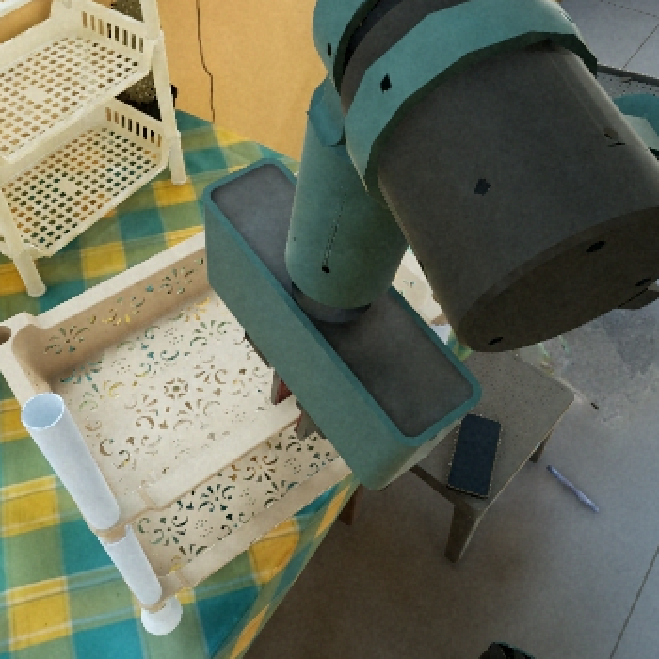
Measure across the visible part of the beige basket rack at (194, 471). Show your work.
Actual size ≈ 22.0 cm
Edge pixels: (99, 284), (247, 547)
Apparent size = √((247 - 99)² + (547 - 284)²) = 302 px
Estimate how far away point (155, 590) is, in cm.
45.8
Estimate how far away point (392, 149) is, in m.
0.15
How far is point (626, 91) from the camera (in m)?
1.44
